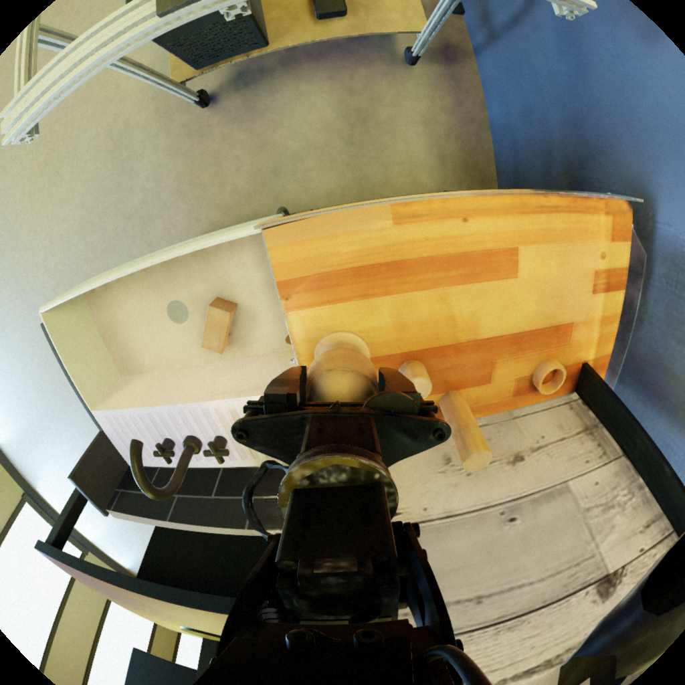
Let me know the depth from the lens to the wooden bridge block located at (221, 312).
33.8 centimetres from the camera.
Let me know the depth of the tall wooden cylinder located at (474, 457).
24.0 centimetres from the camera.
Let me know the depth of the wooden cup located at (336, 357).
18.6 centimetres from the camera.
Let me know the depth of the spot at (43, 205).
63.3 centimetres from the camera.
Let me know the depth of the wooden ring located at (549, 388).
30.6 centimetres from the camera.
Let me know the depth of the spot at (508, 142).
55.0 centimetres from the camera.
